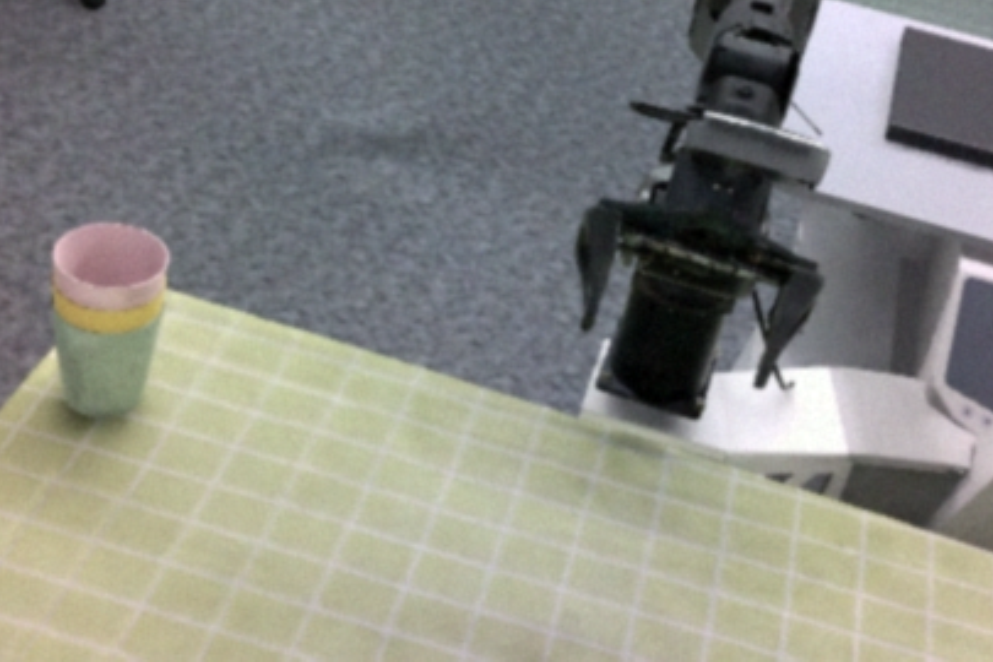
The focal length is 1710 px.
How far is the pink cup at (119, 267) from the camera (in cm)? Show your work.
Physical span: about 7.4 cm
Endpoints: (53, 267), (166, 267)
Apparent span = 166 - 53 = 113 px
Depth = focal length * physical span / apparent span = 1710 * 7.4 / 113 = 112.0 cm
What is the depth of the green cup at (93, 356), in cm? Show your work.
Physical span: about 6.4 cm
Endpoints: (56, 353), (151, 361)
Apparent span = sqrt((151 - 56)^2 + (361 - 353)^2) = 95 px
Depth = focal length * physical span / apparent span = 1710 * 6.4 / 95 = 115.2 cm
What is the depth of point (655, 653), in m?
1.082
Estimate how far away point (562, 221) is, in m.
2.900
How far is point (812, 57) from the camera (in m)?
1.701
